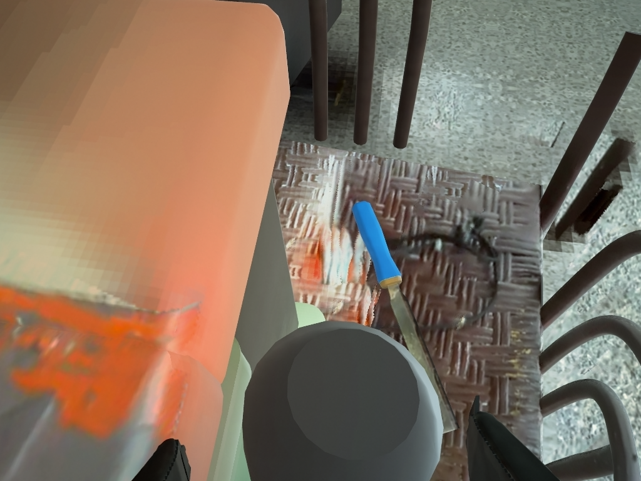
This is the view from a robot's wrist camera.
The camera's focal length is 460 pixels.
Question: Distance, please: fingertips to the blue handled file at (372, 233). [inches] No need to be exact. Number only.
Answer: 15

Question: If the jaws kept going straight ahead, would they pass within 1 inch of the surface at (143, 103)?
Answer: No.

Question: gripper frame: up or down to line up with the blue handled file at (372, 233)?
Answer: down

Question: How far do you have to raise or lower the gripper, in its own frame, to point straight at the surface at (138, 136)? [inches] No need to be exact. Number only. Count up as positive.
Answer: 2

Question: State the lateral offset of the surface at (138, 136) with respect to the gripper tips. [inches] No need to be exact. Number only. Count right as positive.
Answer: -2

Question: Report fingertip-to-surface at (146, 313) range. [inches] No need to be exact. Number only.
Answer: 2

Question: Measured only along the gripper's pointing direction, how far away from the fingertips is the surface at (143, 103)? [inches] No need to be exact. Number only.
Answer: 3

